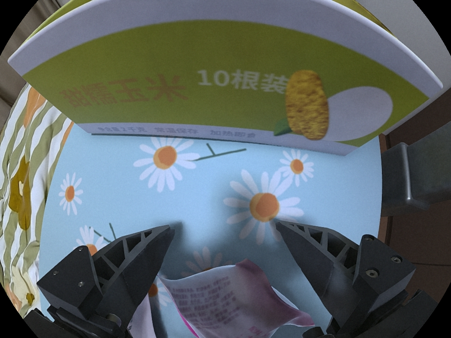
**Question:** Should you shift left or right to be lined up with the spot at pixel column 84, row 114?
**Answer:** left

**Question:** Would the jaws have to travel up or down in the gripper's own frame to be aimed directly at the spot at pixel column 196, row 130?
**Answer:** up

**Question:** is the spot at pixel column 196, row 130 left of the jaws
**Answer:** yes

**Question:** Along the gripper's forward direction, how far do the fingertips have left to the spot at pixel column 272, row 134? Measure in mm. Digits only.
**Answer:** 34

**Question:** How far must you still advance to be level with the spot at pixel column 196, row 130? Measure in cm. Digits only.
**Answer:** 3.9

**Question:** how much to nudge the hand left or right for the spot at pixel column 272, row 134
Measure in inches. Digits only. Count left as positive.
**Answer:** -1.6

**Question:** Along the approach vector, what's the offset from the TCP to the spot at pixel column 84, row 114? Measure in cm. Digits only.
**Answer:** 2.0

